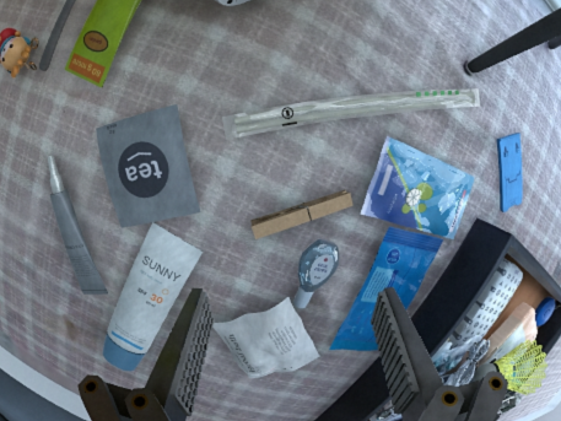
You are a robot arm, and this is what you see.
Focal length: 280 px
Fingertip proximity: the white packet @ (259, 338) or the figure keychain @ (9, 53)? white packet
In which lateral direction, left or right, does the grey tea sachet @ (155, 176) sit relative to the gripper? left
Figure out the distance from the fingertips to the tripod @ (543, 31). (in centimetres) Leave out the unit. 25.3
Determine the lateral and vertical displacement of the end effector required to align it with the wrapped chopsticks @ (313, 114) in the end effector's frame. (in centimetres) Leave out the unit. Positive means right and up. (+1.4, +7.4)
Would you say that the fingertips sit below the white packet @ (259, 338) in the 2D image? no
